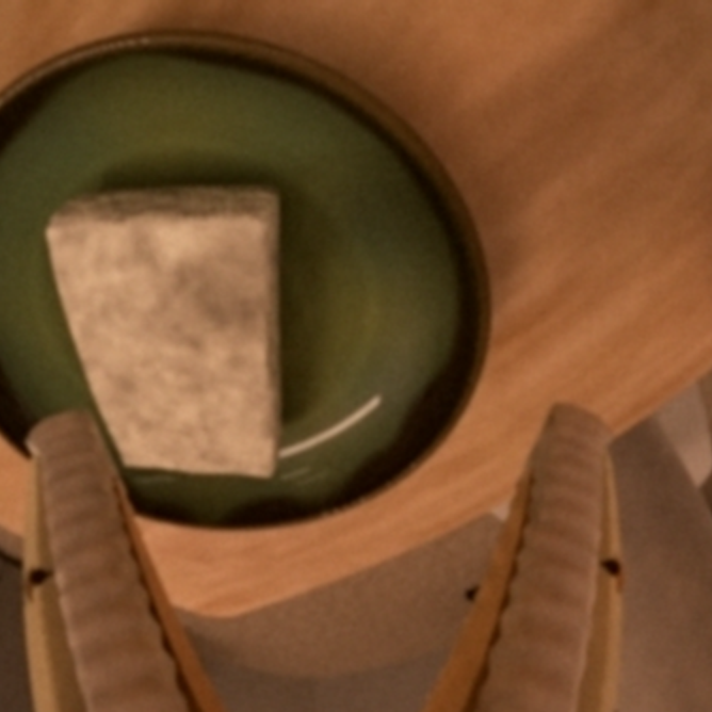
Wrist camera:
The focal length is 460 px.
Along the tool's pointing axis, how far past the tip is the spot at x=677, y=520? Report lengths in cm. 7.0 centimetres
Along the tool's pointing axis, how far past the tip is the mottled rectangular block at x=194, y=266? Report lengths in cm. 3.6 centimetres
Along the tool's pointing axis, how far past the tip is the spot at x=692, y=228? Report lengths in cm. 8.2 centimetres
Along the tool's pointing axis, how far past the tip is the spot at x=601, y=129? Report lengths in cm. 8.2 centimetres
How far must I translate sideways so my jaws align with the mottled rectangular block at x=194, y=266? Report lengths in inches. left 1.3 inches
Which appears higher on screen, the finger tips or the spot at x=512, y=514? the finger tips
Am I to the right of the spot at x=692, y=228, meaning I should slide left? no
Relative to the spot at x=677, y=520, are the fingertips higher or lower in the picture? higher
